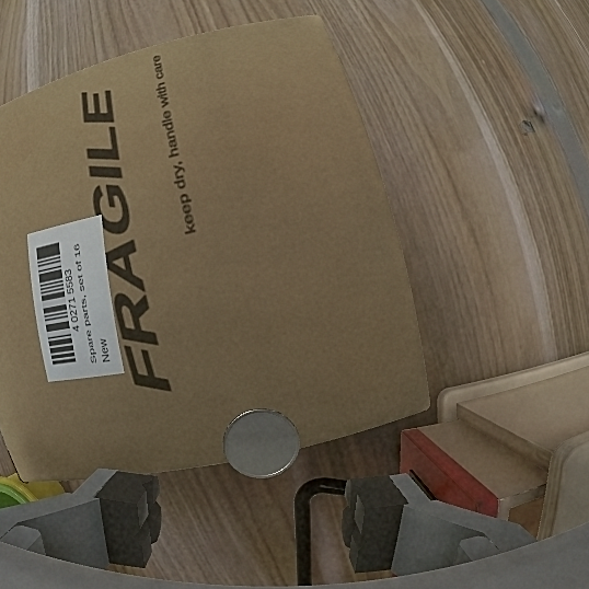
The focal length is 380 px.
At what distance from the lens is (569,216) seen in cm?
21.8

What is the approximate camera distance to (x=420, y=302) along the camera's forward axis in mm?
208

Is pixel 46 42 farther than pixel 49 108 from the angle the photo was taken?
Yes

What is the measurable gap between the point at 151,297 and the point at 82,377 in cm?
3.6

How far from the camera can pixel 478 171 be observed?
0.21 metres

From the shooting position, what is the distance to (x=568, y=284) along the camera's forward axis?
0.22 metres

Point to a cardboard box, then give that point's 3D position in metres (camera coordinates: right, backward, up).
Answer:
[91,312], at (-0.063, -0.107, -0.006)

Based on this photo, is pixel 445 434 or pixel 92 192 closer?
pixel 92 192

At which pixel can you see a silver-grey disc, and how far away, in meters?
(250, 446), 0.112 meters

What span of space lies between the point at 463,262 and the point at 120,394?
7.51 inches

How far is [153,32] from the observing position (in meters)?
0.20

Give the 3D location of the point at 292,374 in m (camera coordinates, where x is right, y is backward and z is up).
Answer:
(0.000, -0.114, -0.024)

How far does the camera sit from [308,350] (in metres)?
0.11

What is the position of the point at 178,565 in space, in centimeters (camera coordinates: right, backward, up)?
(-6.8, -19.4, -17.4)

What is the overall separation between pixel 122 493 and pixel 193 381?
0.154ft

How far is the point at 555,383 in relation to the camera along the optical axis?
0.19 meters

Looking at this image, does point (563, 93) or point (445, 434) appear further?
point (563, 93)

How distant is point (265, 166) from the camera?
0.11 m

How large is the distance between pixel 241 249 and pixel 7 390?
9.7cm
